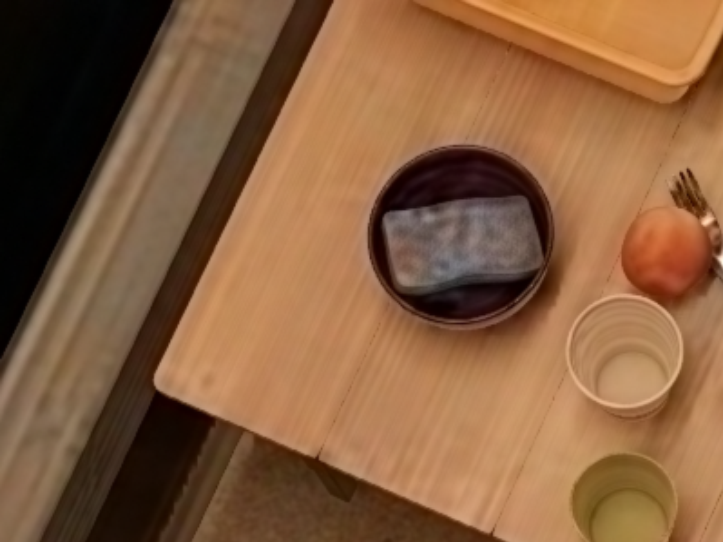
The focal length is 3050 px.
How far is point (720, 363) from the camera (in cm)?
236.8
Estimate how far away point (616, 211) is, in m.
2.404
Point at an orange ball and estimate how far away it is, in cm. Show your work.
Location: (662, 251)
Edge pixels: (621, 251), (712, 251)
Apparent span = 712 - 621 = 91 px
Real span ≈ 6.9 cm
Distance = focal length * real span / apparent span = 3050 * 6.9 / 91 = 231.3 cm
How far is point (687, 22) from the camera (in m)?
2.429
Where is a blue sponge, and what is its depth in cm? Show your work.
Location: (466, 240)
Edge pixels: (386, 255), (537, 234)
Apparent span = sqrt((537 - 386)^2 + (255 - 234)^2) = 152 px
Real span ≈ 12.0 cm
Distance = focal length * real span / apparent span = 3050 * 12.0 / 152 = 240.8 cm
